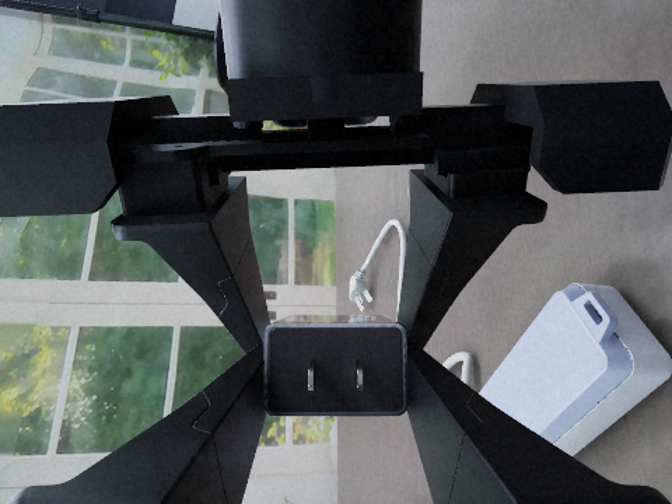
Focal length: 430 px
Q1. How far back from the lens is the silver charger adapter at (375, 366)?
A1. About 12.6 centimeters

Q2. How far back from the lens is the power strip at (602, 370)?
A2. About 17.3 centimeters

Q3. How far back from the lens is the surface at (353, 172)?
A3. About 77.3 centimeters

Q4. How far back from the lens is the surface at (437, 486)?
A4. About 10.9 centimeters

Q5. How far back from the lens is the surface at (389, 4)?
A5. About 10.4 centimeters

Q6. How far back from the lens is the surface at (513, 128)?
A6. About 13.3 centimeters

